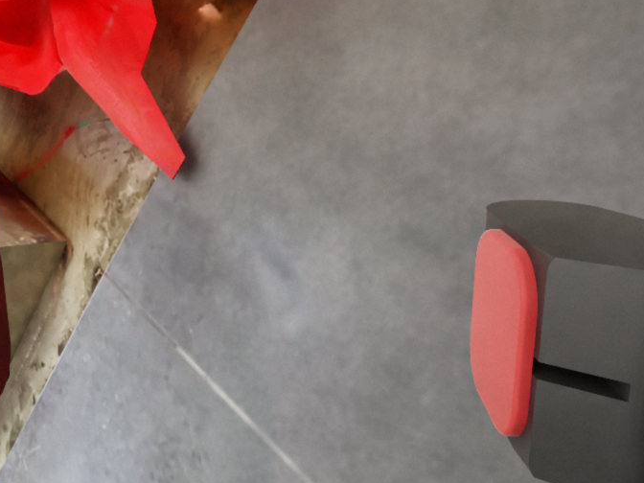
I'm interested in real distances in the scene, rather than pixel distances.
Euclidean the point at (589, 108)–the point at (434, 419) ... 206 mm
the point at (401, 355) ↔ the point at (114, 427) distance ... 264 mm
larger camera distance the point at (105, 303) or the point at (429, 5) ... the point at (105, 303)
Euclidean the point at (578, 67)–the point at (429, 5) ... 94 mm
